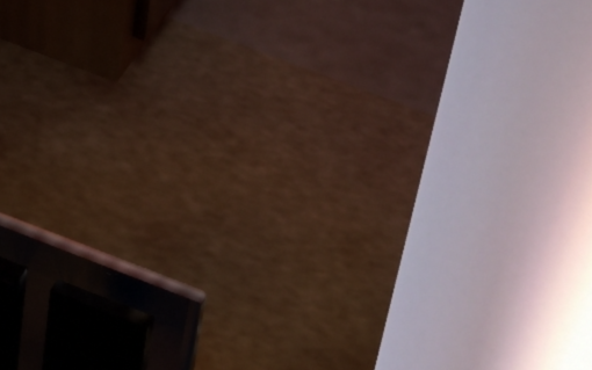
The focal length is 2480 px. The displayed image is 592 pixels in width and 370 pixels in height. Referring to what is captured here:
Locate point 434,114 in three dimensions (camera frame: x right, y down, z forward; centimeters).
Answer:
(15.8, -8.1, 282.7)

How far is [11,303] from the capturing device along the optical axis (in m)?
0.83

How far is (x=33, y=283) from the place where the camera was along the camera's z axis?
0.83 m

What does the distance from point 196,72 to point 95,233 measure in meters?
0.30

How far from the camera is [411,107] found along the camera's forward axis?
283.0 cm

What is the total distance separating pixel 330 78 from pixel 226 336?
1.441 ft

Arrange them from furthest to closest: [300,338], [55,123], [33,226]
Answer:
[55,123]
[300,338]
[33,226]

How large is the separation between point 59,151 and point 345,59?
1.243 ft

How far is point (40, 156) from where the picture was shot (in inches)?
105.54

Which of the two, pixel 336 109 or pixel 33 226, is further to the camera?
pixel 336 109

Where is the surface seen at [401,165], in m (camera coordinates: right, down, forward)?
(0.117, -0.022, 2.754)

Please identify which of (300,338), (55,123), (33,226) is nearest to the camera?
(33,226)

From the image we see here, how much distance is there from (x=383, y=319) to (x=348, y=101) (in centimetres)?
34.2

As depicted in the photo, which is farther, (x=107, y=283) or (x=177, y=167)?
(x=177, y=167)

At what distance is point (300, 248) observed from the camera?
263.3cm

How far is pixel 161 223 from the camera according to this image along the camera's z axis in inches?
103.61

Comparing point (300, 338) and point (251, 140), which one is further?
point (251, 140)

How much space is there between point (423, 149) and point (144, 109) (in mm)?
314

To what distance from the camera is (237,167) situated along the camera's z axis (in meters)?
2.71

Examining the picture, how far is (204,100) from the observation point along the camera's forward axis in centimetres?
278.7

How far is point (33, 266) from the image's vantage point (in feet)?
2.70

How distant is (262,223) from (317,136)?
16.1 cm

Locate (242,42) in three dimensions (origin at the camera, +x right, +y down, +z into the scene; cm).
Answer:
(-6.2, -16.5, 287.1)
